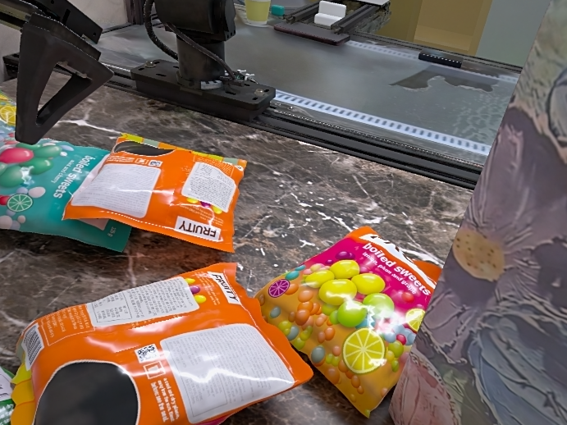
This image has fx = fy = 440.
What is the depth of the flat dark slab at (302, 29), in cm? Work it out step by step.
Physical span ≈ 16.0 cm
Edge pixels: (278, 23), (347, 41)
Span in pixels = √((347 − 278)² + (41 − 23)²) = 71 px
Distance = focal length × physical span ÷ span in pixels = 440 × 16.0 ÷ 71 = 99.2 cm
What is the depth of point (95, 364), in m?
0.24
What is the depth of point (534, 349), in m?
0.17
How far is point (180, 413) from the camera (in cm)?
23.2
